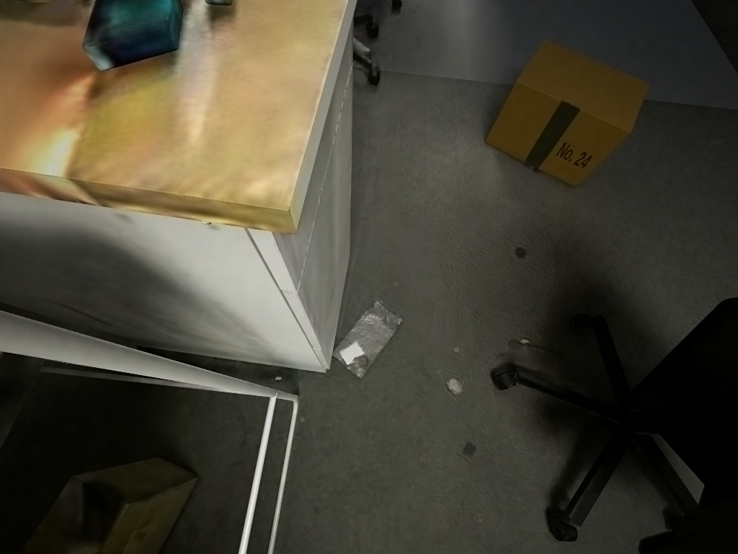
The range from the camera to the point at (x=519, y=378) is 94.4 cm.
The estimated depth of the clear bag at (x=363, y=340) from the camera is 104.4 cm.
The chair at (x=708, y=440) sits 55.0 cm from the camera.
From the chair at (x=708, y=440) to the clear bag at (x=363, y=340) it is 79.8 cm.
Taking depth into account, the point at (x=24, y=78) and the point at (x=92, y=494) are 75.5 cm apart.
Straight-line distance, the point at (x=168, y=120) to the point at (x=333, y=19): 15.1 cm.
